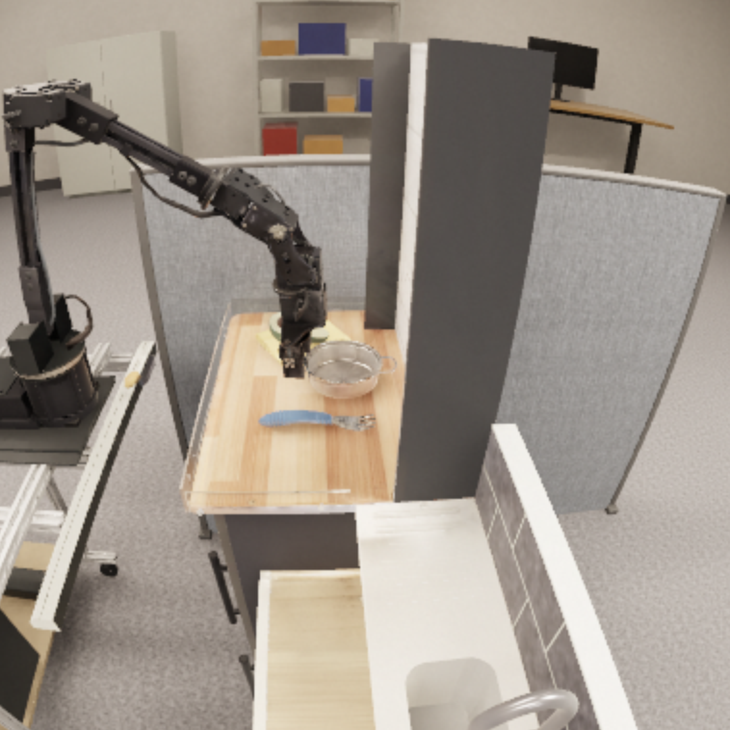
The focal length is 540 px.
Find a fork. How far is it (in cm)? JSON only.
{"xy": [311, 415], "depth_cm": 60.4}
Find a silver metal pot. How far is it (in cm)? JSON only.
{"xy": [336, 368], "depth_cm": 70.7}
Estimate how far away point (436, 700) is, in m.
0.419
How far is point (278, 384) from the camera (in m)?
0.679
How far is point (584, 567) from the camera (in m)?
1.109
